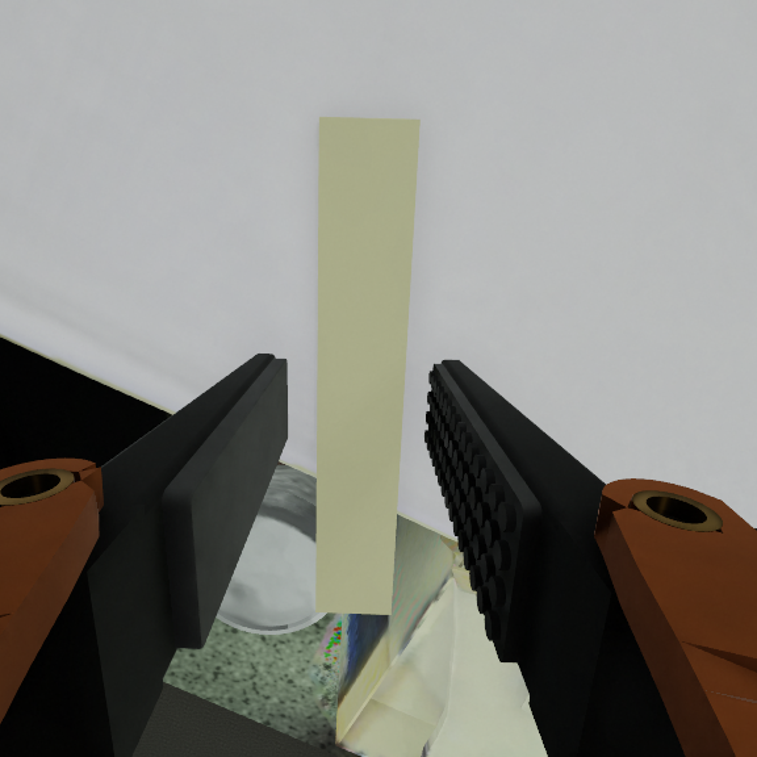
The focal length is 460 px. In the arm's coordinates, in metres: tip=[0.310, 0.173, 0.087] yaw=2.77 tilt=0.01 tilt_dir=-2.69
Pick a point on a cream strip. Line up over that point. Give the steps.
Cream strip: at (368, 216)
Spot straight below the gripper: (357, 378)
Offset right in the picture ~ 0.001 m
Offset up in the picture ~ 0.043 m
Picture right, in the arm's axes = (cos(yaw), sin(yaw)) = (cos(2.77), sin(2.77)) = (-0.932, 0.363)
Picture up, in the arm's axes = (-sin(yaw), cos(yaw)) = (-0.363, -0.932)
Move = offset right * picture right + offset up * picture up = 0.001 * (-0.932, 0.363) + 0.043 * (-0.363, -0.932) = (-0.017, -0.040) m
Goal = tip + move = (0.310, 0.173) + (-0.017, -0.040) = (0.293, 0.133) m
Length of the move = sqrt((-0.017)**2 + (-0.040)**2) = 0.043 m
Lined up to begin with (within 0.02 m)? 0.043 >= 0.02, so no
